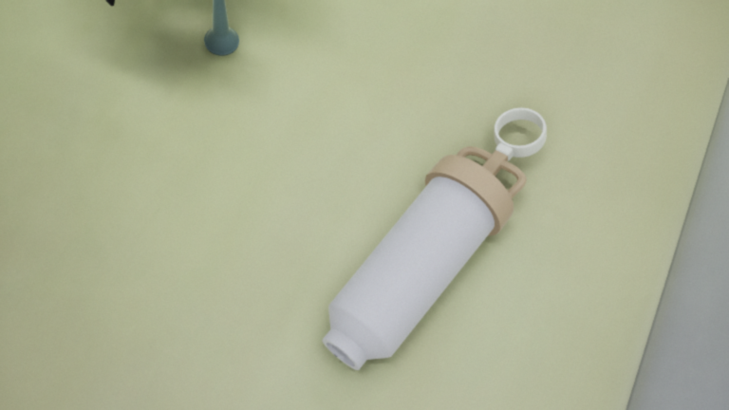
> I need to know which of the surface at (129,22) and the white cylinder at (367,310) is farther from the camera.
the surface at (129,22)
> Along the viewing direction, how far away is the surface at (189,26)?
55.4 cm
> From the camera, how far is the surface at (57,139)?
51.0 cm
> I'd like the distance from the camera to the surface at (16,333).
46.0 cm
